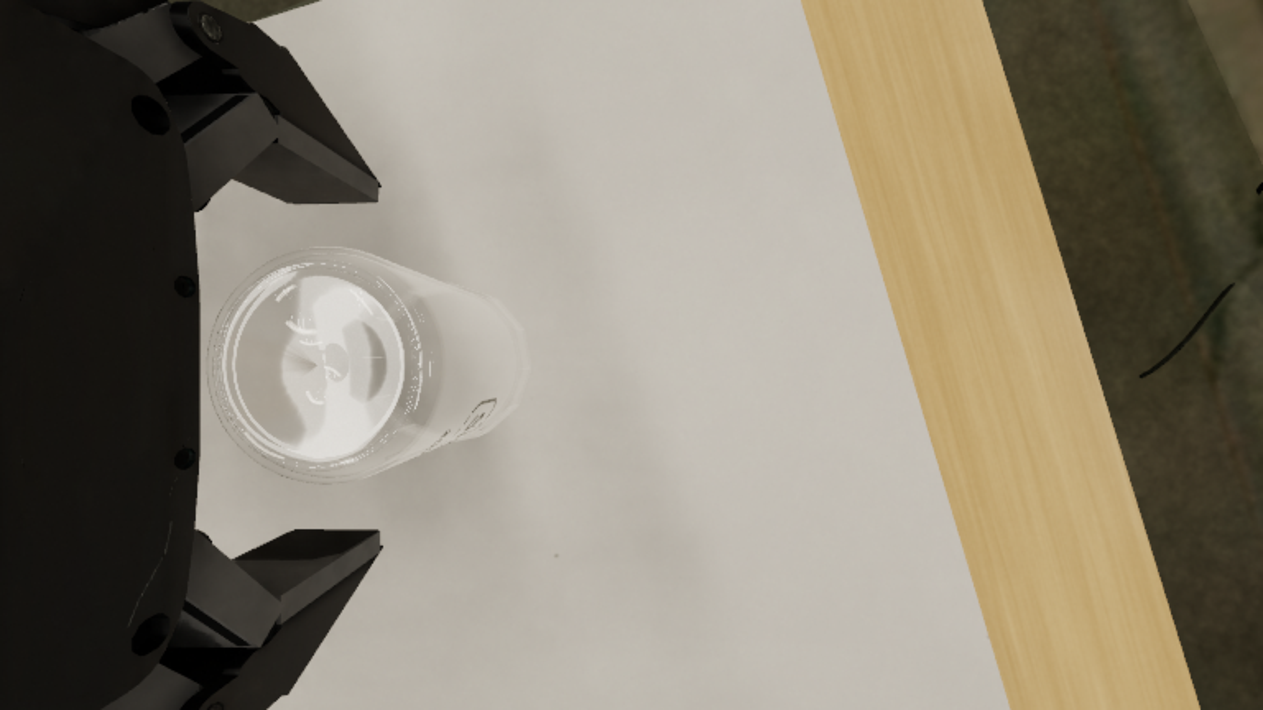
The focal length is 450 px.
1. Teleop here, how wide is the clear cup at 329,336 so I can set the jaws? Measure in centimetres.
Close to 6.7 cm.
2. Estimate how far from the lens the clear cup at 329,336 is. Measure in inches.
5.2 in from the camera.
